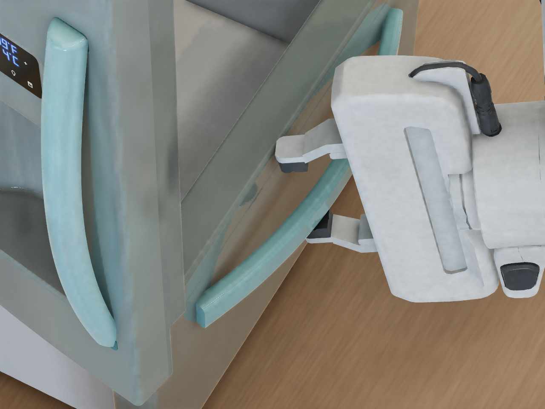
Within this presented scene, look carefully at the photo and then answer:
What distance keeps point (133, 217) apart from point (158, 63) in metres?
0.101

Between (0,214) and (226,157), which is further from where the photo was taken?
(226,157)

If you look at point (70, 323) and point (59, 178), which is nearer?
point (59, 178)

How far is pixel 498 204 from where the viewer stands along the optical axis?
47.91 inches

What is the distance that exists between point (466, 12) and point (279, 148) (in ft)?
1.215

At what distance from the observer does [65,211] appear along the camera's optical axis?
0.975 metres

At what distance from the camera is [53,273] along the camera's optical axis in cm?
112.5

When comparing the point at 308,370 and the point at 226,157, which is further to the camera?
the point at 308,370

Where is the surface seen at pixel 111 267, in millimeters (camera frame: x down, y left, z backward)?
(32, 82, -1046)

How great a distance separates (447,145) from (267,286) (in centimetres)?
21.5

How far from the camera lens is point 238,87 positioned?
150.0 cm

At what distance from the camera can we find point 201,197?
1.240m

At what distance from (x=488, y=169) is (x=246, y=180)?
147 mm

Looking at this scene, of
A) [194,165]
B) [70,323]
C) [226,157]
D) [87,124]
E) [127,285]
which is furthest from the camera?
[194,165]

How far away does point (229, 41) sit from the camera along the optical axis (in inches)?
60.02

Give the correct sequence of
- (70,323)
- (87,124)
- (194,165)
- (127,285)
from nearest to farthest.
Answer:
(87,124)
(127,285)
(70,323)
(194,165)

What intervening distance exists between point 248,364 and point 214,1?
291 millimetres

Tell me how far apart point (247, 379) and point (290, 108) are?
21.4 cm

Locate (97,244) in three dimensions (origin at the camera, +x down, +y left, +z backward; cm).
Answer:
(2.0, 8.8, -103.7)

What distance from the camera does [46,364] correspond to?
1321 mm

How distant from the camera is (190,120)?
1483 millimetres

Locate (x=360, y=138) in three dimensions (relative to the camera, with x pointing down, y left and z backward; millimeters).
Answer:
(-39, -52, -1215)

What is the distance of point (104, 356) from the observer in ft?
3.716
